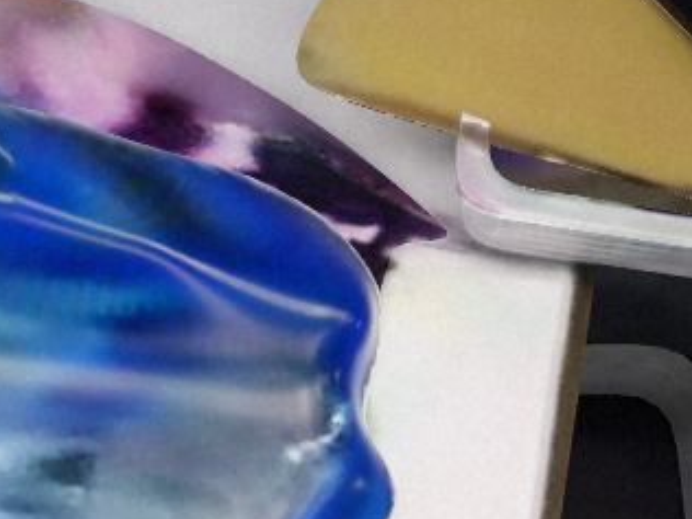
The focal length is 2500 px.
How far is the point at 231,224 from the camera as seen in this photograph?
1542 mm

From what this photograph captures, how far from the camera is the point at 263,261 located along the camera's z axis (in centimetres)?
153.1

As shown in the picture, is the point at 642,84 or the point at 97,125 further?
the point at 97,125

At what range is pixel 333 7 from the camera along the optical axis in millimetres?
1577

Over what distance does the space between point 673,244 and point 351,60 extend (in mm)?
230

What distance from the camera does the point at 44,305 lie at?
4.983 ft

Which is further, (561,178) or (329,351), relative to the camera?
(561,178)

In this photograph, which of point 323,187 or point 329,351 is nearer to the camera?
point 329,351

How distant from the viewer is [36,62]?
5.547 feet

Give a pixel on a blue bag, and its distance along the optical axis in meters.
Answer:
(110, 303), 1.518 meters

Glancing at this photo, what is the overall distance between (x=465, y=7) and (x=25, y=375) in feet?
1.181

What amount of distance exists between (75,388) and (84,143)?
0.155 metres

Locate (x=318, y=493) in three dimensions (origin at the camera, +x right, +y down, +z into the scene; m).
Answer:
(-0.017, 0.142, 1.516)

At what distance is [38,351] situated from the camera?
4.994 ft

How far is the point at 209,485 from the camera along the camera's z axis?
59.20 inches

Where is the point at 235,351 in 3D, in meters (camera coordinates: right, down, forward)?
(-0.067, 0.056, 1.524)

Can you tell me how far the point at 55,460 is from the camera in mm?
1506

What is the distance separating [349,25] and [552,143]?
0.148 meters
